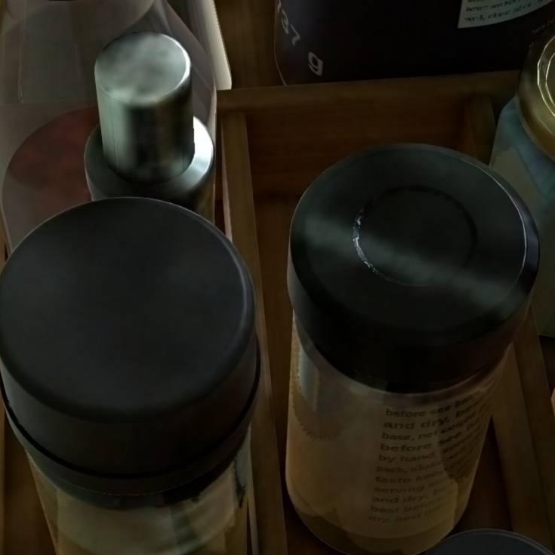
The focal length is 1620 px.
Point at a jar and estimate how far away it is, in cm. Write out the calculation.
Pixel: (87, 408)
Edge pixels: (0, 388), (259, 388)
Apparent size = 259 - 0 = 259 px
True size ~ 4.6 cm
Depth = focal length * true size / apparent size = 1620 * 4.6 / 259 = 28.8 cm
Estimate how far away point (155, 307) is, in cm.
27.1
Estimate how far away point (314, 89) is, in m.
0.415
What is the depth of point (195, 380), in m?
0.264
